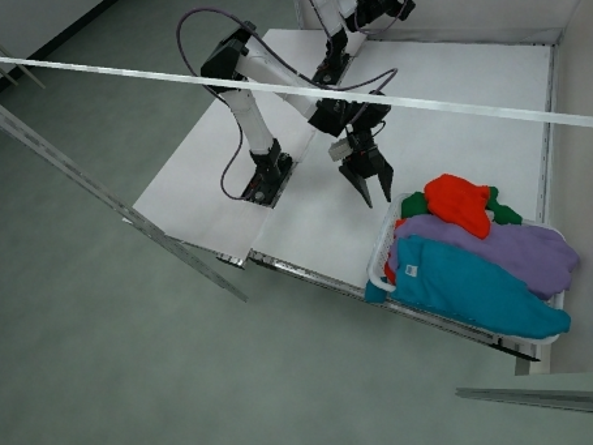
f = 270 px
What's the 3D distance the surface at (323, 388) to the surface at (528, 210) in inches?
Around 42.4 inches.

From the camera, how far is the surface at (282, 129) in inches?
It's about 41.3 inches away.

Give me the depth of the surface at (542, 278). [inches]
Its depth is about 19.6 inches.

